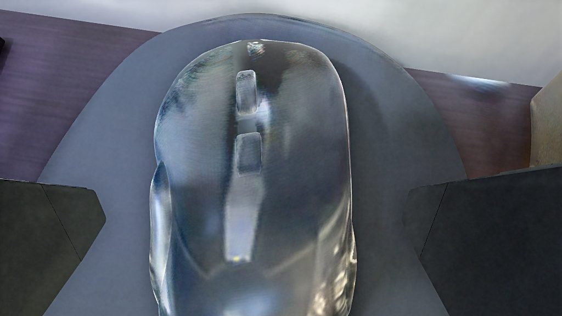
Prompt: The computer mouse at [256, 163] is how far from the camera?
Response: 87 mm

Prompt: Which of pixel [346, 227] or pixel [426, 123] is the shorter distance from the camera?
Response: pixel [346, 227]

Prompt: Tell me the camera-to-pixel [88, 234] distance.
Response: 83 mm

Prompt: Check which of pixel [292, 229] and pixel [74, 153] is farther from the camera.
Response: pixel [74, 153]

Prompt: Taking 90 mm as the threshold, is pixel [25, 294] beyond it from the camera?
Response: no

